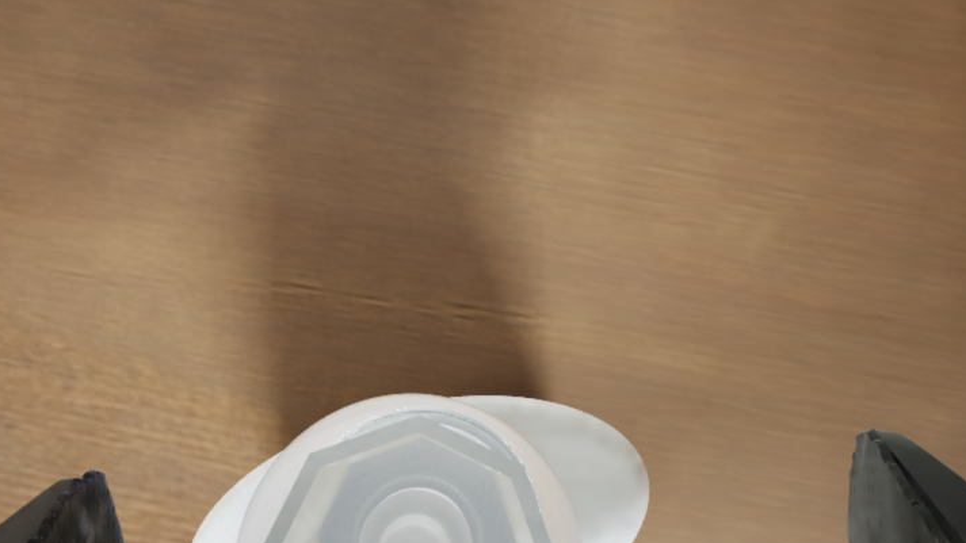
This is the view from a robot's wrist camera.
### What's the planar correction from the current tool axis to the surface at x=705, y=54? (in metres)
0.064 to the right, 0.011 down

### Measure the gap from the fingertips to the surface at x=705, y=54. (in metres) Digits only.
0.180

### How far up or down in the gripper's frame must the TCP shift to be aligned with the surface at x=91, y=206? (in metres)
0.038 down

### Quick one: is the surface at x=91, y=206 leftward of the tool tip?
yes

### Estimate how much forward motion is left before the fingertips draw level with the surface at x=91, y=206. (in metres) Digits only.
0.144

